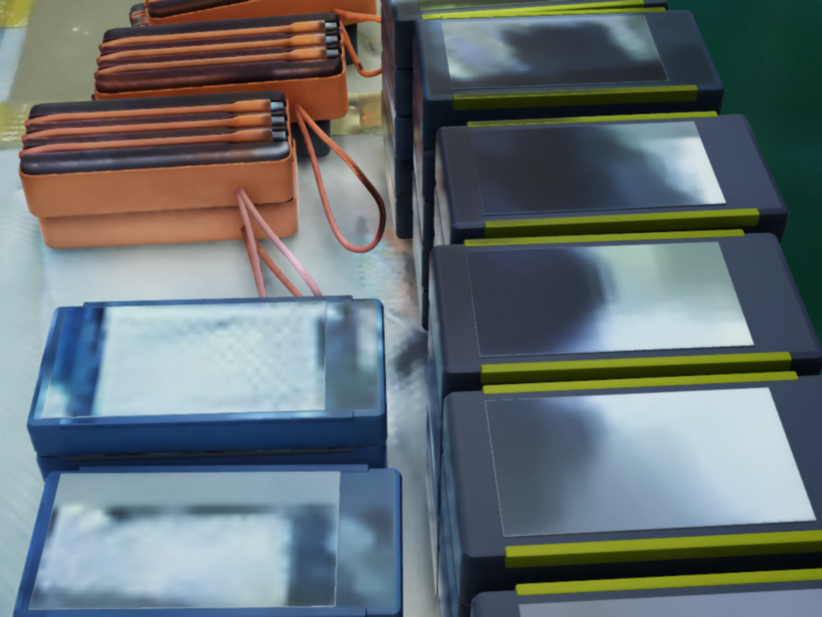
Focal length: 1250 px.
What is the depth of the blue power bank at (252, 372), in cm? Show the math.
Actual size ≈ 15.0 cm
Opposite edges: (36, 379), (385, 369)
Size in pixels = √((385 − 36)² + (379 − 369)²) = 349 px
Depth = focal length × actual size / size in pixels = 1250 × 15.0 / 349 = 53.7 cm
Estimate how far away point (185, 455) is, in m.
0.536
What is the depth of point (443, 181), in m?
0.537
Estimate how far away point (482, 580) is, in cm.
40.5
